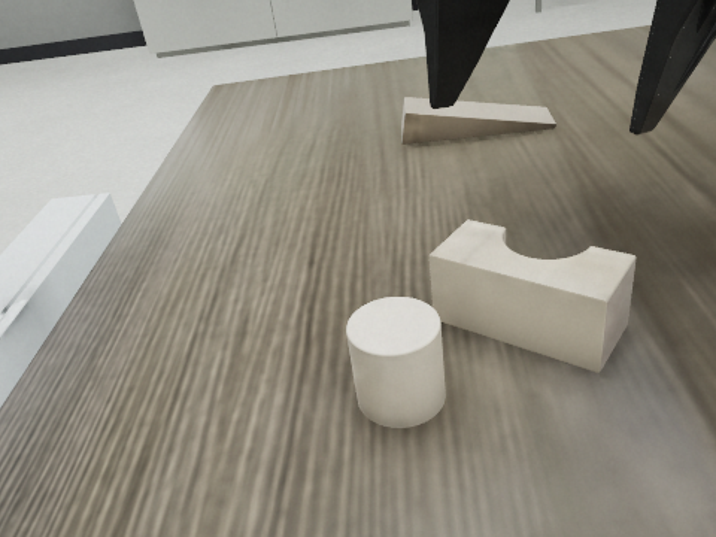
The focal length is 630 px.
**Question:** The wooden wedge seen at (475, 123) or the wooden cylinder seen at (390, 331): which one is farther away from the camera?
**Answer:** The wooden wedge.

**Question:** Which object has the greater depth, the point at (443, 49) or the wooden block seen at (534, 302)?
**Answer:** The point at (443, 49).

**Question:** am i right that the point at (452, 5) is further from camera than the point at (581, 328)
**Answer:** Yes.

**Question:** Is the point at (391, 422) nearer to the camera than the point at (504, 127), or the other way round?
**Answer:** The point at (391, 422).

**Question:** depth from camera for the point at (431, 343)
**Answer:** 185 millimeters.

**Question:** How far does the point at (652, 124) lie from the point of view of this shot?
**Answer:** 198 millimeters.

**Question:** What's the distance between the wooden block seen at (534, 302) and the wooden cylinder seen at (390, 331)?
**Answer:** 51 millimeters.

